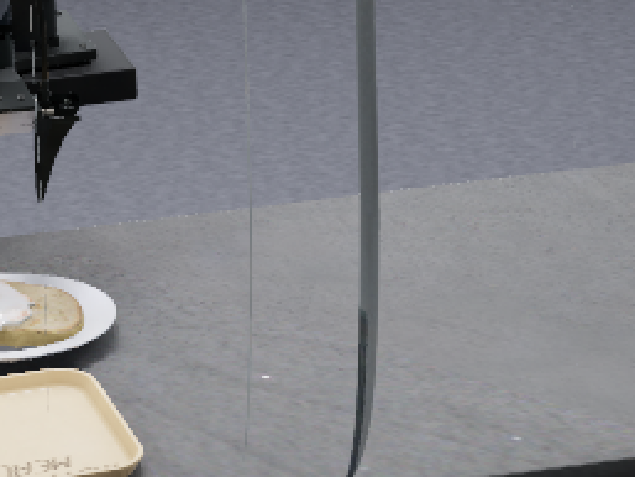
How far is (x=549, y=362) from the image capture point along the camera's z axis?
312.6 centimetres

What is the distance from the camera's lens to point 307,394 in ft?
10.101

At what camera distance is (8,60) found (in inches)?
126.85

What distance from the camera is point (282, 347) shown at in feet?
10.418

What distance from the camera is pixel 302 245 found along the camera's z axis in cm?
340.1

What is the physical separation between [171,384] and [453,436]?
26.7cm

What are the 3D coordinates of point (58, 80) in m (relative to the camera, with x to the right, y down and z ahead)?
(-0.253, -0.154, 3.526)

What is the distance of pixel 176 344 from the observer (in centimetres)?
318.8

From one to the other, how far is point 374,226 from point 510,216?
2.259 feet

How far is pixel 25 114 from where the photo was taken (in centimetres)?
315.8

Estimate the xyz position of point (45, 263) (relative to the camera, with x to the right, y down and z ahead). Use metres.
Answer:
(-0.254, 0.023, 3.381)

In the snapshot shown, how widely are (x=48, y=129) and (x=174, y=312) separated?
0.199m

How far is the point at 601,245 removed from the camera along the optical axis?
3375 millimetres

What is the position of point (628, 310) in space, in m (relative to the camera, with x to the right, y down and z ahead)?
(0.275, 0.063, 3.229)

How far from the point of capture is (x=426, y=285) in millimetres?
3299
